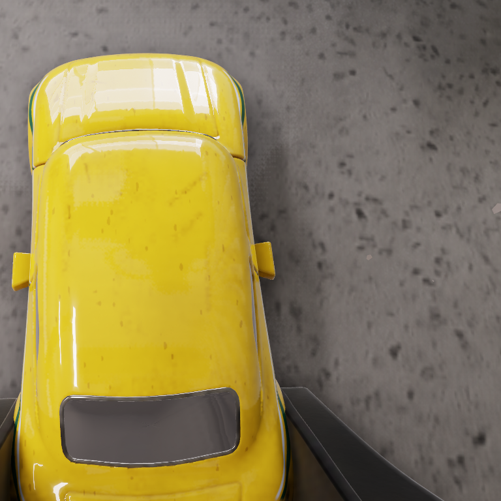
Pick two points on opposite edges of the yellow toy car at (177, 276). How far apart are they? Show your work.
True span ~ 4.7 cm
Opposite edges: (12, 276), (274, 276)
Span in the image = 274 - 12 = 262 px
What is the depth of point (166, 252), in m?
0.103
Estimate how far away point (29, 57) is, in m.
0.171
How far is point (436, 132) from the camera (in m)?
0.171
